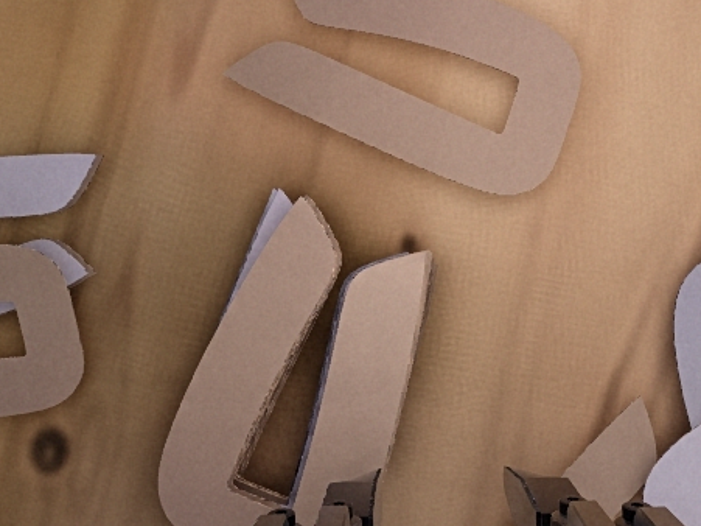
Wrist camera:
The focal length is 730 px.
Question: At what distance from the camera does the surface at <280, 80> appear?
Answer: Approx. 10.7 in.

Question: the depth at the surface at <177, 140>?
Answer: Approx. 10.9 in.

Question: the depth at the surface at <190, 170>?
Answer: Approx. 10.9 in.

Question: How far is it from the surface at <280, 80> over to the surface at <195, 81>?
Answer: Approx. 1.3 in.

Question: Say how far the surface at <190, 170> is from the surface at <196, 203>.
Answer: Approx. 0.5 in.

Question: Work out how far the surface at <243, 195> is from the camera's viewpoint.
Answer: Approx. 10.8 in.

